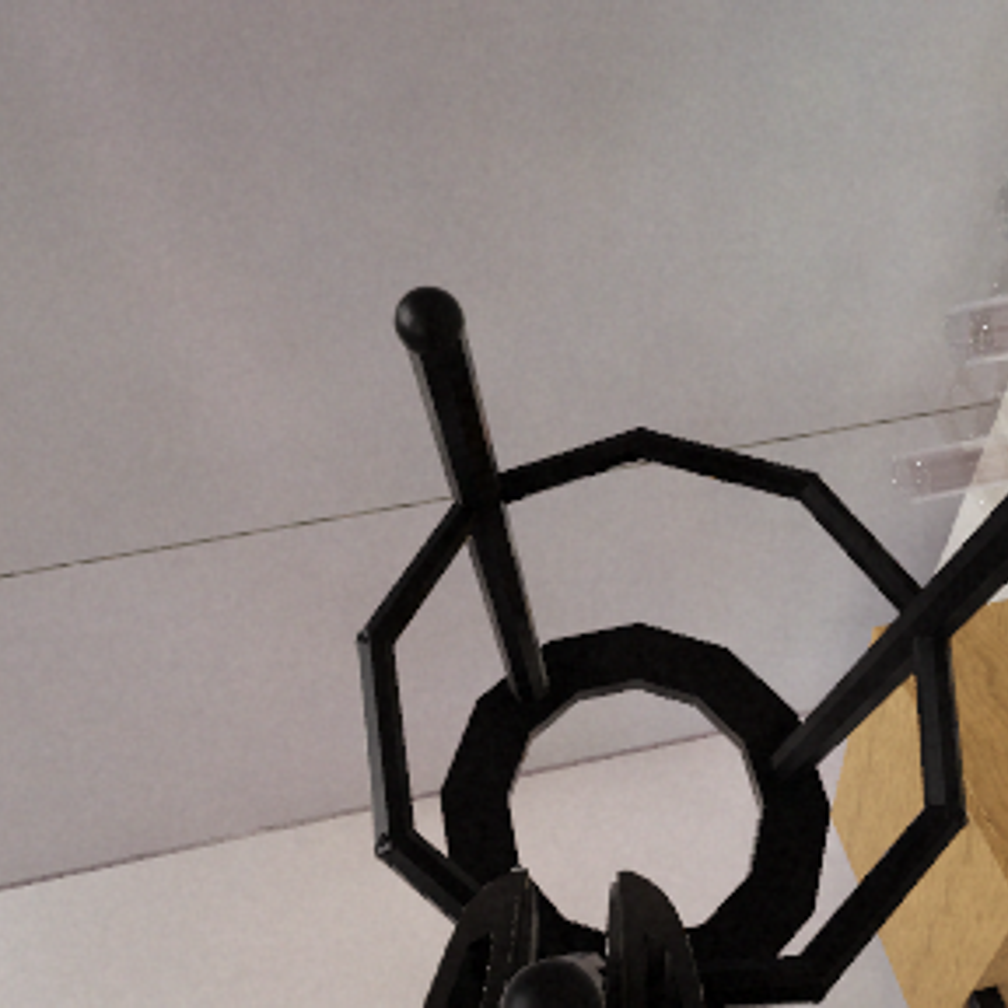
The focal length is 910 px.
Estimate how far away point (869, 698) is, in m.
0.182
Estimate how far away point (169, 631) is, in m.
0.633
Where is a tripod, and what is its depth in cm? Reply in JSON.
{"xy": [477, 799], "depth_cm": 22.0}
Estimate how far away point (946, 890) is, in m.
0.536
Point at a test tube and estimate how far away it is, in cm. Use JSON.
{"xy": [995, 320], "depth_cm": 41.6}
